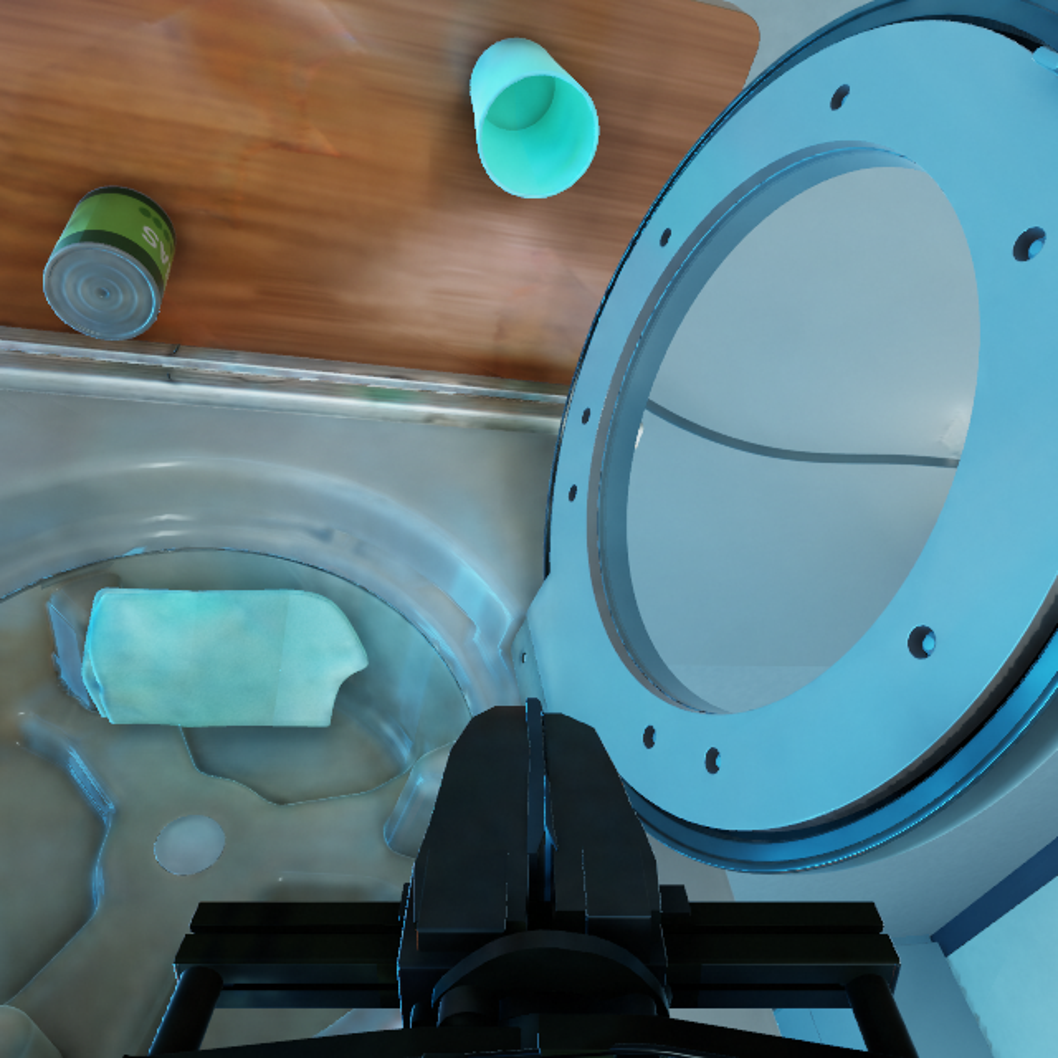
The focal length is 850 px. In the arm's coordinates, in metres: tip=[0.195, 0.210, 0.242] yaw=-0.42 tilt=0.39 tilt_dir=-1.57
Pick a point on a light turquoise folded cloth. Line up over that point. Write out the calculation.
Light turquoise folded cloth: pixel (293, 671)
Where the gripper would land: (416, 133)
Error right in the image ≈ -0.089 m
Error up in the image ≈ -0.200 m
Image right, in the arm's axes = (cos(yaw), sin(yaw)) = (cos(-0.42), sin(-0.42)) = (0.913, -0.408)
Image up, in the arm's axes = (-sin(yaw), cos(yaw)) = (0.408, 0.913)
Move = error right × image right + error up × image up = -0.089 × (0.913, -0.408) + (-0.200) × (0.408, 0.913) = (-0.163, -0.146) m
New position = tip + move = (0.195, 0.210) + (-0.163, -0.146) = (0.032, 0.064) m
Length of the move = √((-0.163)² + (-0.146)²) = 0.219 m
Lined up already (within 0.02 m)? 0.219 ≥ 0.02, so no
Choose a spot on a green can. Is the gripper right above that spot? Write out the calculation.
Green can: pixel (131, 243)
Where the gripper would land: (416, 133)
Error right in the image ≈ -0.124 m
Error up in the image ≈ -0.021 m
Image right, in the arm's axes = (cos(yaw), sin(yaw)) = (cos(-0.42), sin(-0.42)) = (0.913, -0.408)
Image up, in the arm's axes = (-sin(yaw), cos(yaw)) = (0.408, 0.913)
Move = error right × image right + error up × image up = -0.124 × (0.913, -0.408) + (-0.021) × (0.408, 0.913) = (-0.122, 0.031) m
New position = tip + move = (0.195, 0.210) + (-0.122, 0.031) = (0.073, 0.241) m
Length of the move = √((-0.122)² + 0.031²) = 0.126 m
Lined up (within 0.02 m)? 0.126 ≥ 0.02, so no
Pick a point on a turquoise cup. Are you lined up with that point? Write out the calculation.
Turquoise cup: pixel (541, 104)
Where the gripper would land: (416, 133)
Error right in the image ≈ 0.058 m
Error up in the image ≈ 0.010 m
Image right, in the arm's axes = (cos(yaw), sin(yaw)) = (cos(-0.42), sin(-0.42)) = (0.913, -0.408)
Image up, in the arm's axes = (-sin(yaw), cos(yaw)) = (0.408, 0.913)
Move = error right × image right + error up × image up = 0.058 × (0.913, -0.408) + 0.010 × (0.408, 0.913) = (0.057, -0.015) m
New position = tip + move = (0.195, 0.210) + (0.057, -0.015) = (0.252, 0.195) m
Length of the move = √(0.057² + (-0.015)²) = 0.059 m
Lined up (within 0.02 m)? 0.059 ≥ 0.02, so no
